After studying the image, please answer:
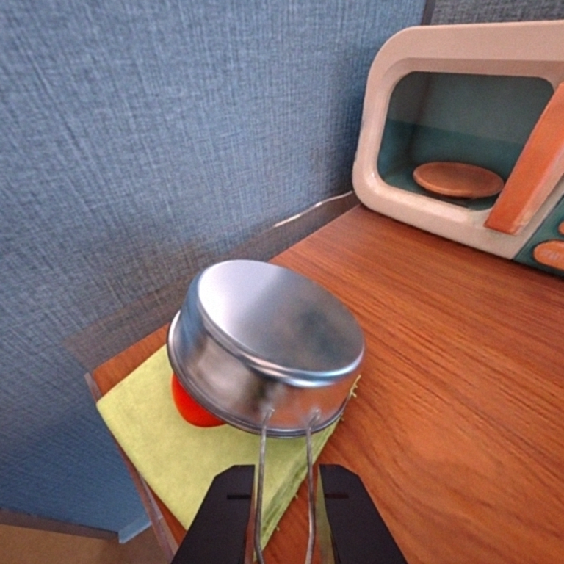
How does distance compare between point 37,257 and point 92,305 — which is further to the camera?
point 92,305

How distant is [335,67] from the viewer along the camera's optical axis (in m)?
0.262

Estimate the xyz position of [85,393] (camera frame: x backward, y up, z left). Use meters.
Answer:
(-0.337, -0.140, 0.248)

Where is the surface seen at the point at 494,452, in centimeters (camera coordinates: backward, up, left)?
(-12.9, -8.3, -10.3)

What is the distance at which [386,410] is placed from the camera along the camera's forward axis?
0.145 metres

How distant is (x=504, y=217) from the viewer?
206 mm

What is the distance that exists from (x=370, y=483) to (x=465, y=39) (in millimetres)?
278

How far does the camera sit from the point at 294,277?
0.159 m

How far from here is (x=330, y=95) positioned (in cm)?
27.6

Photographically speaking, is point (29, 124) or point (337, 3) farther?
point (337, 3)

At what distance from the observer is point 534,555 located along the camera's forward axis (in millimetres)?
104

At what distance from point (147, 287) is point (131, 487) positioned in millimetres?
497

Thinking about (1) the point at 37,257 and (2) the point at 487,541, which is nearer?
(2) the point at 487,541

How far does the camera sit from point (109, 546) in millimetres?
628

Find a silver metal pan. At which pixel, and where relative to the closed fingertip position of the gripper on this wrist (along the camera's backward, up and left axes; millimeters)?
[241, 330], offset (-16, 47, 17)

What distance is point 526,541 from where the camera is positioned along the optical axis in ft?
0.351

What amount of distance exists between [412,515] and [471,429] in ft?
0.174

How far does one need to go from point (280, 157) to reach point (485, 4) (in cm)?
22.3
